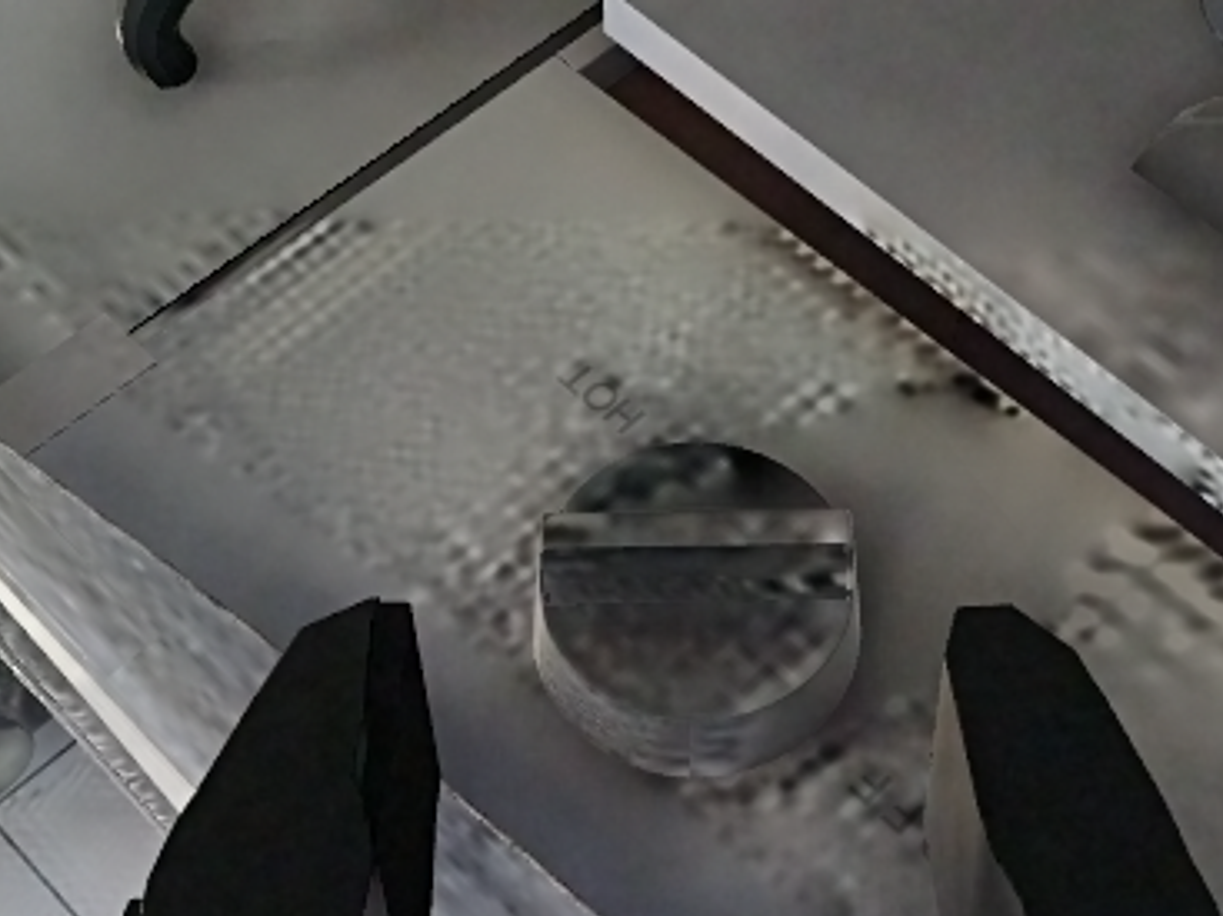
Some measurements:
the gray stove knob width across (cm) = 4
